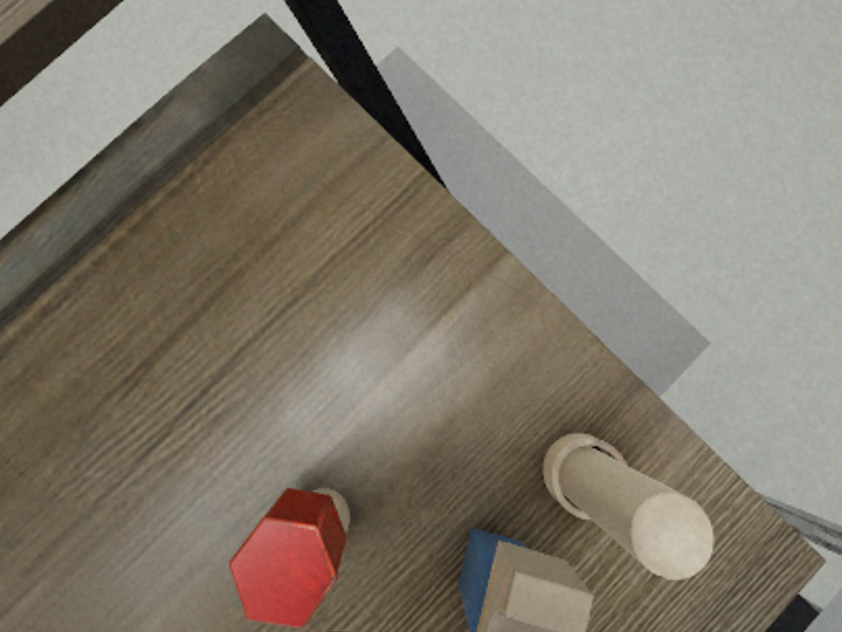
Query: Tell me the actual length of the tall wooden cylinder seen at x=680, y=535.
(a) 134 millimetres
(b) 75 millimetres
Result: b
Query: how wide would u say the red faceted block seen at x=267, y=572 is
(a) 55 millimetres
(b) 117 millimetres
(c) 80 millimetres
(d) 38 millimetres
Result: d
Query: Quick check: how far is the red faceted block seen at x=267, y=572 from the wooden ring seen at x=553, y=464?
(a) 239 millimetres
(b) 390 millimetres
(c) 146 millimetres
(d) 638 millimetres
Result: c
Query: Does the tall wooden cylinder seen at x=680, y=535 fit in 71 millimetres of space side to side?
(a) No
(b) Yes
Result: b
Query: Which is nearer to the camera, would you say: the wooden ring seen at x=553, y=464 or the red faceted block seen at x=267, y=572?
(a) the wooden ring
(b) the red faceted block
Result: b
